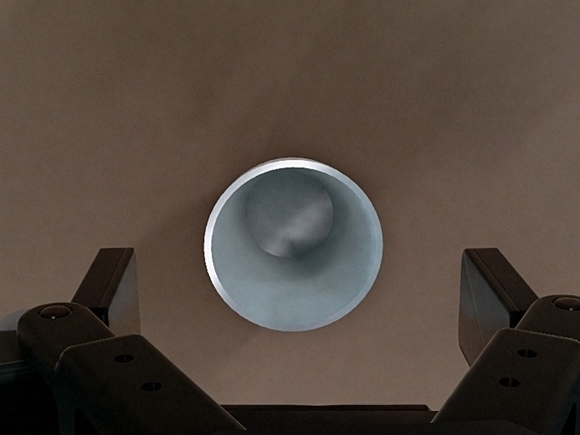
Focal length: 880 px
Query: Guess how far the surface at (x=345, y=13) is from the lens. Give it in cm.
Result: 24.9cm.
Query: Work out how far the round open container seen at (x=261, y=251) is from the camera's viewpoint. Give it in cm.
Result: 26.0cm.
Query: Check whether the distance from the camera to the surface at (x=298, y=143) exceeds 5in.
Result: Yep.
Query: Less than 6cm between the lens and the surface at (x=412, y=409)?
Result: Nope.
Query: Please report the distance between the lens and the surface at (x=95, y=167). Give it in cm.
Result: 25.7cm.
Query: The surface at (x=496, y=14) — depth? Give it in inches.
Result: 9.9in.
